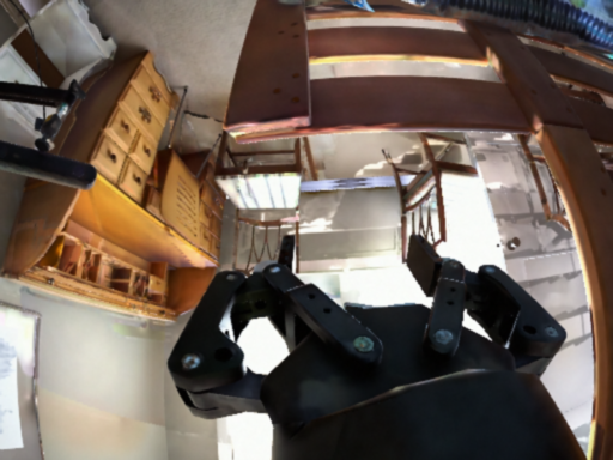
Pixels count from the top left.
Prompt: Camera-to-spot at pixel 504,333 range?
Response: Approximately 9.8 centimetres.

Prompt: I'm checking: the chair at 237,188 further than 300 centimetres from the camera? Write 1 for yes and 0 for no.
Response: 0

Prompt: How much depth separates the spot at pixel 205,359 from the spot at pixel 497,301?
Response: Approximately 3.9 centimetres.

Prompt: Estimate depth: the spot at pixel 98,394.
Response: Approximately 115.1 centimetres.

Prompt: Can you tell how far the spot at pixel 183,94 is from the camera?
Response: Approximately 134.7 centimetres.

